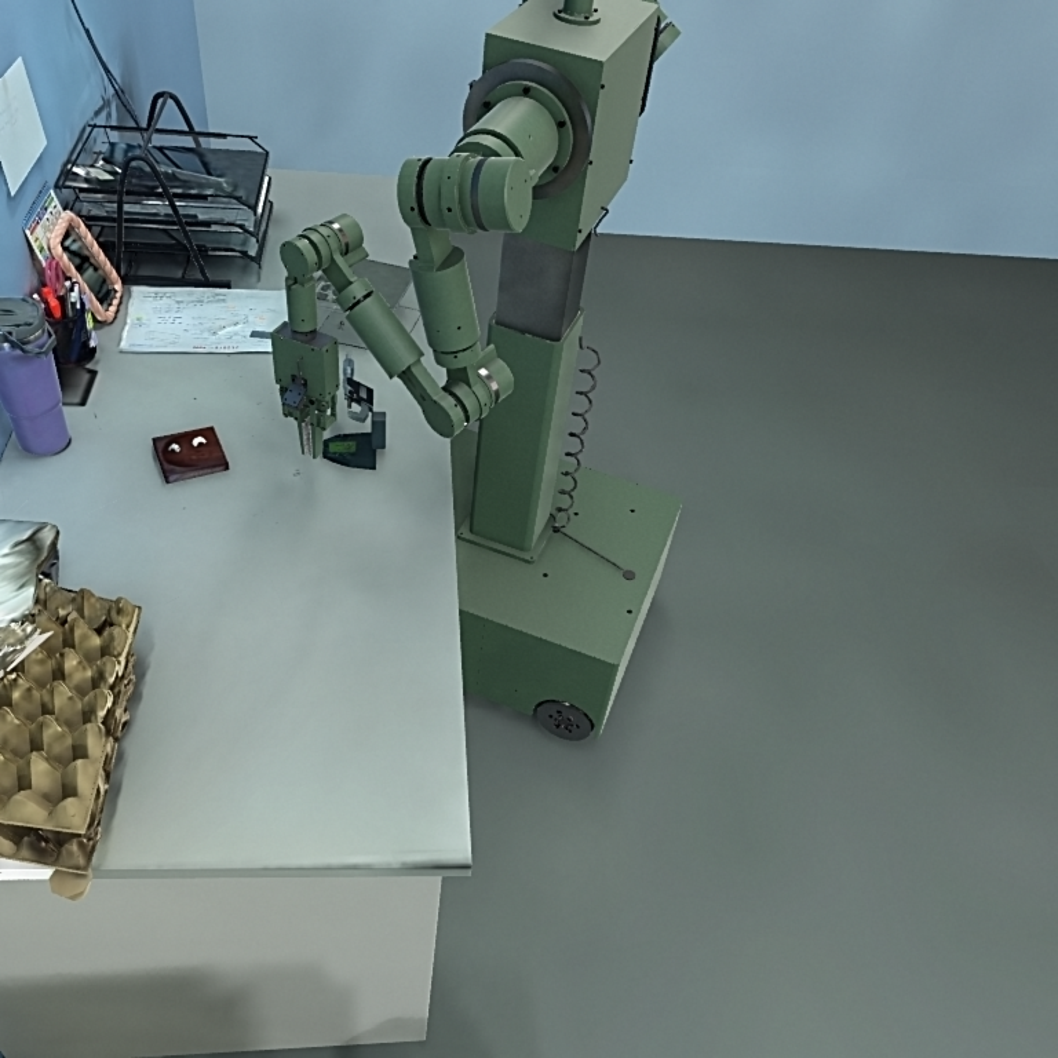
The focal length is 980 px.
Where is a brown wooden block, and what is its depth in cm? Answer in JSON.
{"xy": [171, 469], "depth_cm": 158.9}
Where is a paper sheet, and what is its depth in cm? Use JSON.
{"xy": [159, 317], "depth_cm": 190.8}
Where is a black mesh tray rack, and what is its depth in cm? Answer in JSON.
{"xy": [218, 192], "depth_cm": 194.0}
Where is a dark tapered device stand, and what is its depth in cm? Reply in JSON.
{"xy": [346, 444], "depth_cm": 169.2}
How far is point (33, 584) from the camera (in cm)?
118.2
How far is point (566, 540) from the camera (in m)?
2.167
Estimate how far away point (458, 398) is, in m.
1.435
